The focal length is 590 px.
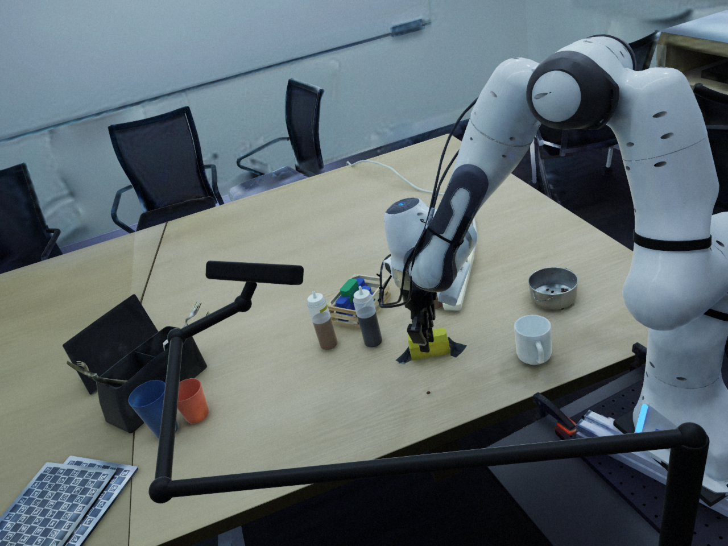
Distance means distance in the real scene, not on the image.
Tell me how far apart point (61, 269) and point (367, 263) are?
1231 millimetres

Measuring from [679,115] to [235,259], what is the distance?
5.029ft

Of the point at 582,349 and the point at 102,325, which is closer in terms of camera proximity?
the point at 582,349

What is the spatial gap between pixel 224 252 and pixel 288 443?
98.7 centimetres

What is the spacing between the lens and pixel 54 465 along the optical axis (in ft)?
4.433

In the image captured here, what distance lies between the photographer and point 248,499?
1178mm

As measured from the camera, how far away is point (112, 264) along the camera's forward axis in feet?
7.187

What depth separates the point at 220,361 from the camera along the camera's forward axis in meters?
1.574

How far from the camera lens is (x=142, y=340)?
1677 mm

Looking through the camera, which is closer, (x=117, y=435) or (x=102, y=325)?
(x=117, y=435)

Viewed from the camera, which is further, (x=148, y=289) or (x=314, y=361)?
(x=148, y=289)

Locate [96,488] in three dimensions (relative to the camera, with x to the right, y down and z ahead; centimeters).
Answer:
(-57.5, 46.3, 126.7)

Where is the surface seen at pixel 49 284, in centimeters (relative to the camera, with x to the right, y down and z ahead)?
(-115.1, 4.1, 216.1)

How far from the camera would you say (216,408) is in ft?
4.669

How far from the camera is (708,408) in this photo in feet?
3.097

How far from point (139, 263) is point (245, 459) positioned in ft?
3.743

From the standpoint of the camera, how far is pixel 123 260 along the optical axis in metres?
2.205
